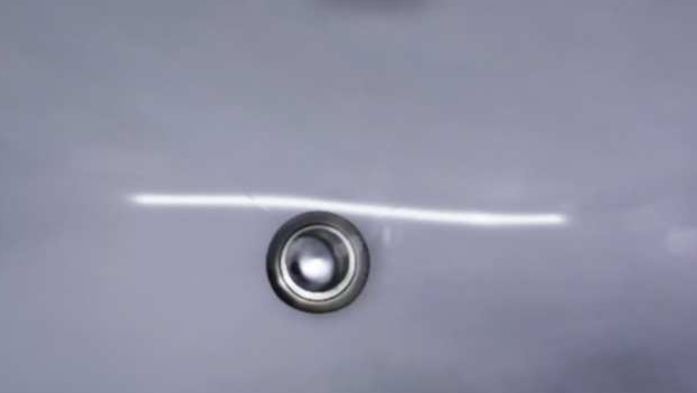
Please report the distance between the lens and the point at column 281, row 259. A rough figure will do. 39cm
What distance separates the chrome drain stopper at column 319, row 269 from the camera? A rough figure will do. 38cm
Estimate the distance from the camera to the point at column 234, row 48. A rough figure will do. 37cm
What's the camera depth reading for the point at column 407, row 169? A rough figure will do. 40cm
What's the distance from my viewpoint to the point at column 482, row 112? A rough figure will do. 39cm
